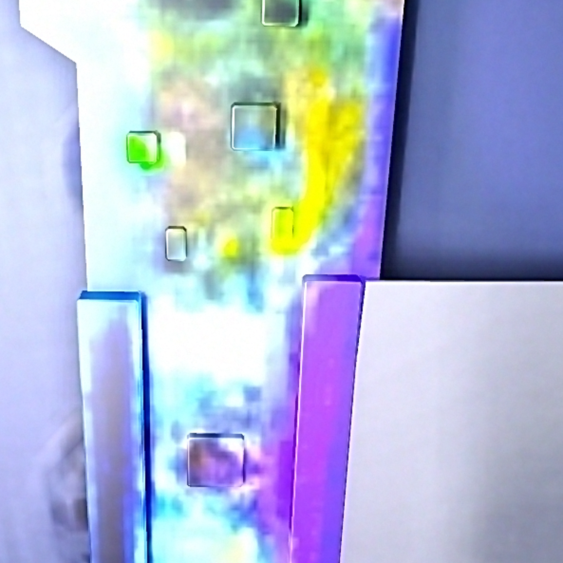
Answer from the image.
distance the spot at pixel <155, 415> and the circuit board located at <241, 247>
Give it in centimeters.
about 2.0cm

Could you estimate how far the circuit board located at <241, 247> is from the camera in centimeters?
about 8.3cm

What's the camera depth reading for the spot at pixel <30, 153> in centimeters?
about 8.8cm

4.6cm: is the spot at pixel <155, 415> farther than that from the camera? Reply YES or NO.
YES

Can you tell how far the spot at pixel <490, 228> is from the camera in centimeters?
about 9.7cm

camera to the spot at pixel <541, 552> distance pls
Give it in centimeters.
about 9.9cm

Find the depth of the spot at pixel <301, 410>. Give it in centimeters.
about 8.7cm

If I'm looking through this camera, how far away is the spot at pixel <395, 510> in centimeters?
about 9.3cm

